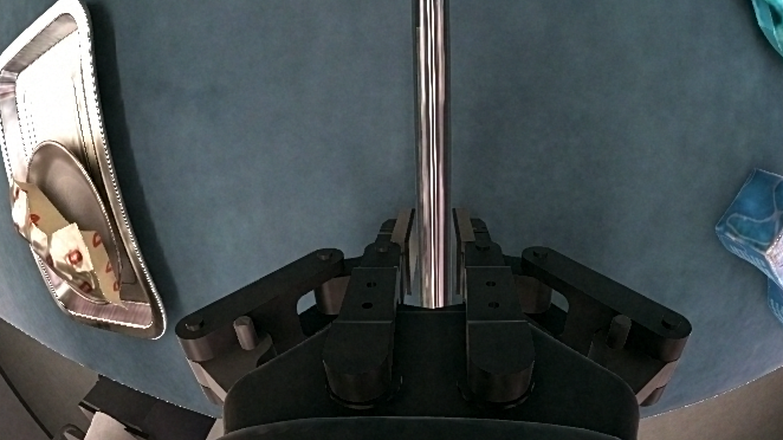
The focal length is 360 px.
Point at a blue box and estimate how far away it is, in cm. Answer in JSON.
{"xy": [772, 231], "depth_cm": 13.2}
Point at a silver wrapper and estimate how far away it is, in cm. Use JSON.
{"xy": [83, 267], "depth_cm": 14.7}
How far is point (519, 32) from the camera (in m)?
0.151
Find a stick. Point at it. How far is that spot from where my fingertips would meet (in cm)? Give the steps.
Where the fingertips would meet: pixel (434, 235), depth ≈ 15.5 cm
Stick: pixel (437, 53), depth ≈ 12.6 cm
Ahead = object depth - fingertip depth = 12.6 - 15.5 = -2.9 cm
Right of the fingertips ≈ 0.1 cm
Down from the fingertips ≈ -6.9 cm
Straight-line distance = √(ahead² + right² + down²) = √((-2.9)² + 0.1² + (-6.9)²) = 7.5 cm
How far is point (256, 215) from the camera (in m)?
0.183
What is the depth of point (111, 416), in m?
0.295
